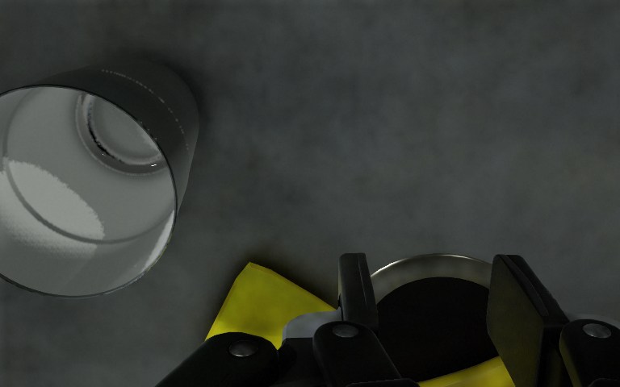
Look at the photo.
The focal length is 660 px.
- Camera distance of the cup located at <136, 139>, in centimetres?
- about 29.0 centimetres
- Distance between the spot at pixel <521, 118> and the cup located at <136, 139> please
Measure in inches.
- about 6.7 inches
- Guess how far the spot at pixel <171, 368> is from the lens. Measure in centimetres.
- about 33.1 centimetres
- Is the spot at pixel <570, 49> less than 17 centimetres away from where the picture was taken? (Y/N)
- N
